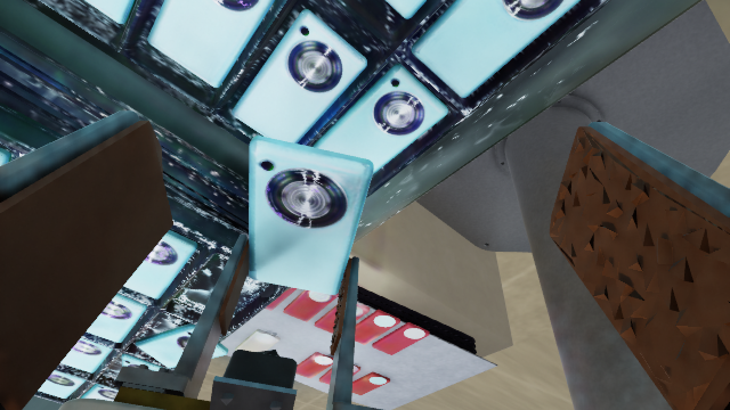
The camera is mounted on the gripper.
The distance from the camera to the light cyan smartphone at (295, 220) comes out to 20.6 centimetres.
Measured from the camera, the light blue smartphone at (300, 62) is 28.8 centimetres away.
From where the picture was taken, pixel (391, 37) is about 27.3 centimetres away.
